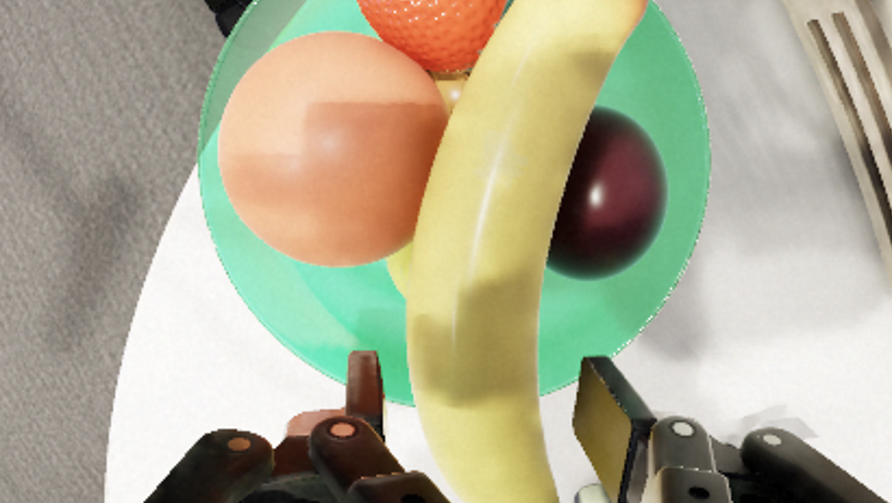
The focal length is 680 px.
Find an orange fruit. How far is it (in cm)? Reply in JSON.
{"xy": [299, 112], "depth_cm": 16.7}
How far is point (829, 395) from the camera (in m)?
0.270
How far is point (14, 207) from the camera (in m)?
1.087
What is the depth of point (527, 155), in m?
0.157
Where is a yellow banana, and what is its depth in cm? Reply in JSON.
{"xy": [486, 212], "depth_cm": 16.0}
